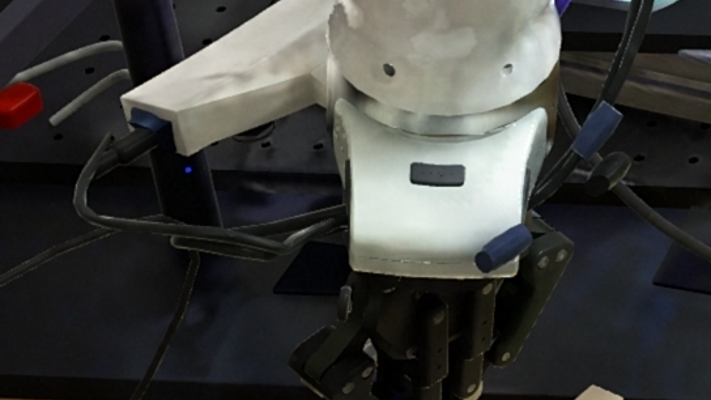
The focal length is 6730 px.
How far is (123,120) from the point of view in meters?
3.128

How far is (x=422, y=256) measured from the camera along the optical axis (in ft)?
8.115

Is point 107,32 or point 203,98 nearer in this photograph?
point 203,98

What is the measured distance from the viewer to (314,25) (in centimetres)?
258.0

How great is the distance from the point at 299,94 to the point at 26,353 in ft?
1.594

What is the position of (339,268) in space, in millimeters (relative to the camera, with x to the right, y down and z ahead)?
(-7, 31, 3031)

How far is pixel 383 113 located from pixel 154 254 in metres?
0.584

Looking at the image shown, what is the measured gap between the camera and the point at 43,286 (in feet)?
10.035

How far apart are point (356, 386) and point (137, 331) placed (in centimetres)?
45.2

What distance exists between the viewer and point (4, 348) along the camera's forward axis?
119.19 inches

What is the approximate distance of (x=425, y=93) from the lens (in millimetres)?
2478

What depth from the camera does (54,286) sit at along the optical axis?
10.031ft

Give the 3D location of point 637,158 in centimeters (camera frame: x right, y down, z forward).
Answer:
(12.7, -1.9, 304.5)

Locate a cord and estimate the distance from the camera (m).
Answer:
(663,226), 2.952 m

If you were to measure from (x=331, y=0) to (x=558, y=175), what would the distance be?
0.134m

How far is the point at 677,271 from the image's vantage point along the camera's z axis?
2.991m
